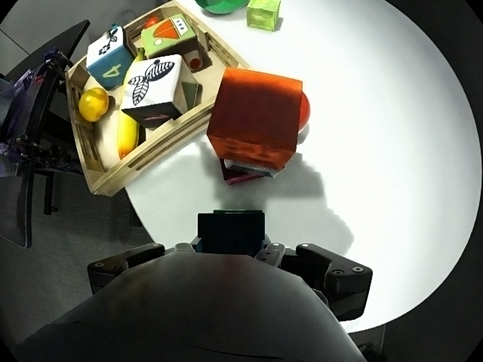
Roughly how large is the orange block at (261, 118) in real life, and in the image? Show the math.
Real size ≈ 5.4 cm
Edges: (212, 109), (298, 126)
Size in the image = √((298 - 212)² + (126 - 109)²) = 88 px
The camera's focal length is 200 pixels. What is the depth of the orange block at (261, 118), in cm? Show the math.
Depth = focal length × real size / size in the image = 200 × 5.4 / 88 = 12.3 cm
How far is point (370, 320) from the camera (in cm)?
23.3
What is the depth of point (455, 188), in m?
0.26
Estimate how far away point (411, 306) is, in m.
0.23
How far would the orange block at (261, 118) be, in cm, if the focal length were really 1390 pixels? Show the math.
Depth = focal length × real size / size in the image = 1390 × 5.4 / 88 = 85.3 cm
